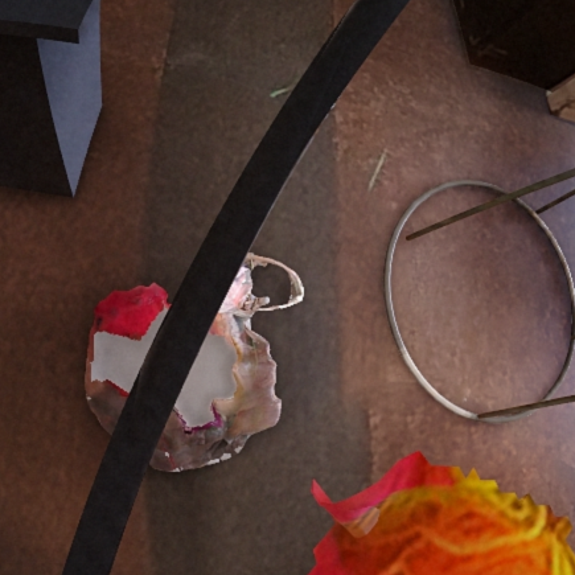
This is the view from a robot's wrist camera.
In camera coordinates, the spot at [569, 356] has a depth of 28 in.
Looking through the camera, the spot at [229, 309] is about 20 in away.
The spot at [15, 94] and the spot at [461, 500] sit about 16 in from each other.
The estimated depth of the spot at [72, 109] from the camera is 17 in.
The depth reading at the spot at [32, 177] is 20 in.
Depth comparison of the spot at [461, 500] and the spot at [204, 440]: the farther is the spot at [204, 440].
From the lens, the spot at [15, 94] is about 14 in away.
